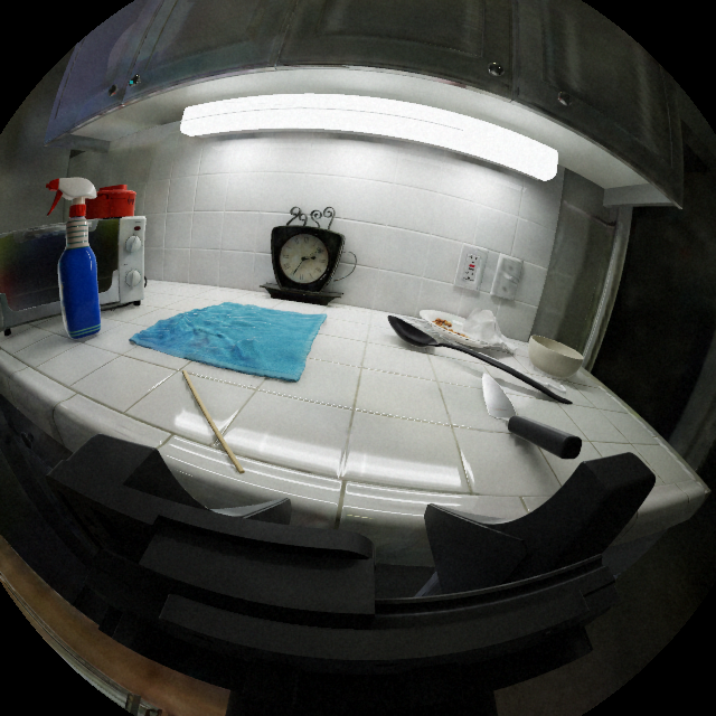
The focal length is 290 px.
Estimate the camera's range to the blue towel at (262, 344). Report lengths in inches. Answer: 16.3
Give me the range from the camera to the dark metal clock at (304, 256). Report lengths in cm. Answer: 66.1
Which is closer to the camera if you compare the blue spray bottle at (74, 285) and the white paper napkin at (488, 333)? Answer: blue spray bottle
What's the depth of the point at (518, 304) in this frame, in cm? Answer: 70.2
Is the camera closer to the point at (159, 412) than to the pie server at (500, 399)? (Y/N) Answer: Y.
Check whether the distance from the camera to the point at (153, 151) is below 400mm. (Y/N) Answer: N.
